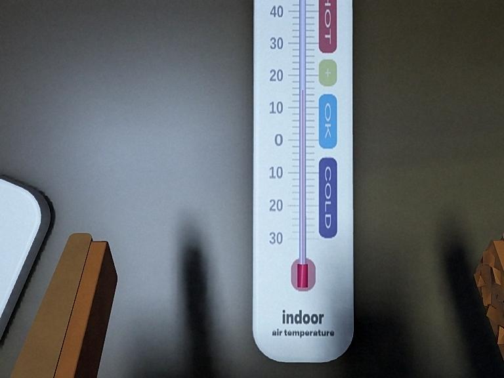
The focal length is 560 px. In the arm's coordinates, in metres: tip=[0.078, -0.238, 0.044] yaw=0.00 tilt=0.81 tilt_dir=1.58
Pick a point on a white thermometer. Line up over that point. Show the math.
White thermometer: at (296, 135)
Going straight down, the gripper lands at: (281, 243)
Error right in the image ~ 0.005 m
Error up in the image ~ 0.033 m
Image right, in the arm's axes = (cos(yaw), sin(yaw)) = (cos(0.00), sin(0.00)) = (1.000, 0.000)
Image up, in the arm's axes = (-sin(yaw), cos(yaw)) = (0.000, 1.000)
Move = error right * image right + error up * image up = 0.005 * (1.000, 0.000) + 0.033 * (0.000, 1.000) = (0.005, 0.033) m
Goal = tip + move = (0.078, -0.238) + (0.005, 0.033) = (0.083, -0.205) m
Length of the move = sqrt(0.005**2 + 0.033**2) = 0.033 m
Lined up already (within 0.02 m)? 0.033 >= 0.02, so no
